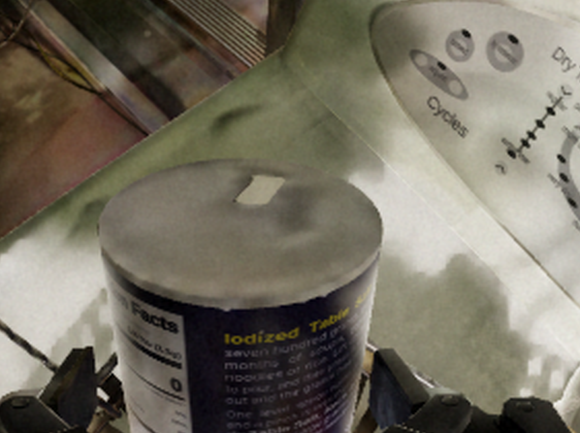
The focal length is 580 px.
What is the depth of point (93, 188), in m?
0.36
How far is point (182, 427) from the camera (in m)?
0.16
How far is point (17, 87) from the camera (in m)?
1.53
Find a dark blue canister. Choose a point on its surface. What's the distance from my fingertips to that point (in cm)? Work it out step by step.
Where the fingertips would meet: at (232, 361), depth ≈ 18.4 cm
Dark blue canister: at (215, 320), depth ≈ 13.7 cm
Forward = object depth − fingertip depth = 13.7 − 18.4 = -4.7 cm
Right of the fingertips ≈ -0.4 cm
Down from the fingertips ≈ -2.6 cm
Straight-line distance = √(forward² + right² + down²) = √((-4.7)² + (-0.4)² + (-2.6)²) = 5.4 cm
